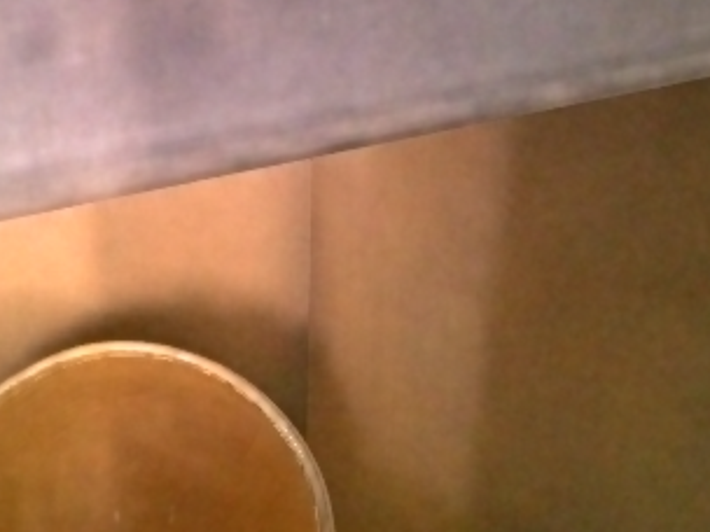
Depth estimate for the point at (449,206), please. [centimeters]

around 14cm

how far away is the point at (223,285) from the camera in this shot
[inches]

around 7in

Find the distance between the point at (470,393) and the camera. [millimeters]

around 146mm

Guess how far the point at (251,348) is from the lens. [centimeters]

around 18cm

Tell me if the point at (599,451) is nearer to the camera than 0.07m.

no

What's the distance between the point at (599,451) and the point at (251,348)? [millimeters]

around 58mm

